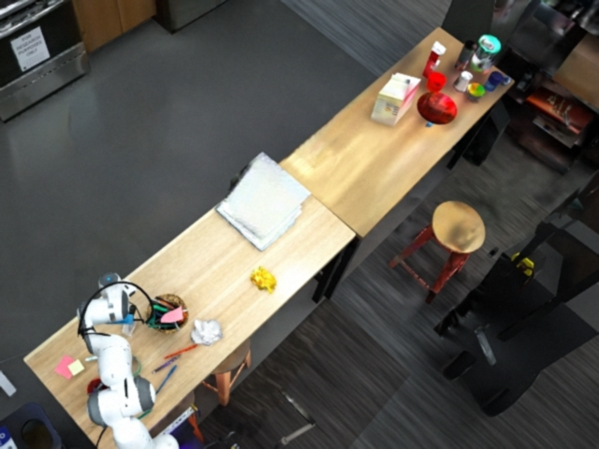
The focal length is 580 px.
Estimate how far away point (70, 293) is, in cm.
362.2
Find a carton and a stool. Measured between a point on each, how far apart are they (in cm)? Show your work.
Carton: at (401, 89), depth ≈ 311.1 cm
Stool: at (448, 231), depth ≈ 336.7 cm
Offset in the image plane ≈ 82.7 cm
Depth offset = 336.7 − 311.1 = 25.6 cm
Total distance = √(offset in the image plane² + depth offset²) = √(82.7² + 25.6²) = 86.6 cm
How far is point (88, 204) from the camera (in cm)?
391.6
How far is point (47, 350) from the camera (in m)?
2.501
